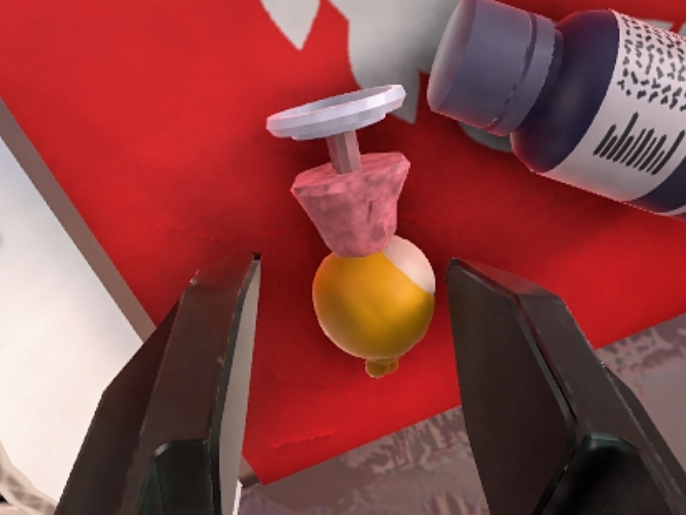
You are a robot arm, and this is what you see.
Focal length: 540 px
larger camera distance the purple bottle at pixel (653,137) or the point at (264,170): point at (264,170)
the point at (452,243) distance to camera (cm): 11.4
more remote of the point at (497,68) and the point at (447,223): point at (447,223)
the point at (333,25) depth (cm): 9.9
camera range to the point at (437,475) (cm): 12.1
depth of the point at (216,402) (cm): 6.0
